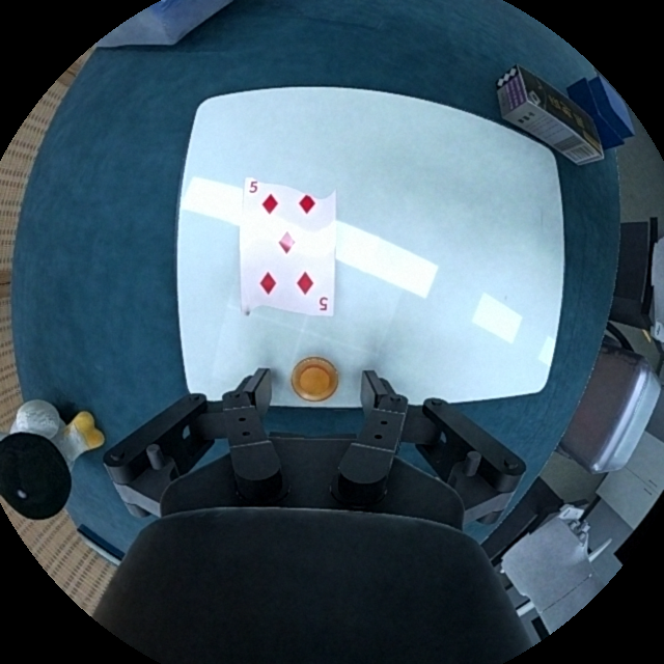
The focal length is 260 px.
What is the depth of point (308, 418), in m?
0.17
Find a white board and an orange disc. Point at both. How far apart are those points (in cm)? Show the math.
White board: at (475, 310), depth ≈ 15.6 cm
Orange disc: at (314, 387), depth ≈ 15.6 cm
Difference across the image ≈ 11.9 cm
Depth difference = 15.6 − 15.6 = 0.0 cm
Distance = √(difference across the image² + depth difference²) = √(11.9² + 0.0²) = 11.9 cm
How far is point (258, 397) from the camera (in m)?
0.12
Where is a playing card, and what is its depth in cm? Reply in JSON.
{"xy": [288, 221], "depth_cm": 13.9}
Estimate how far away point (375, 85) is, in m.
0.12
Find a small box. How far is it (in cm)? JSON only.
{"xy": [525, 113], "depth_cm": 10.8}
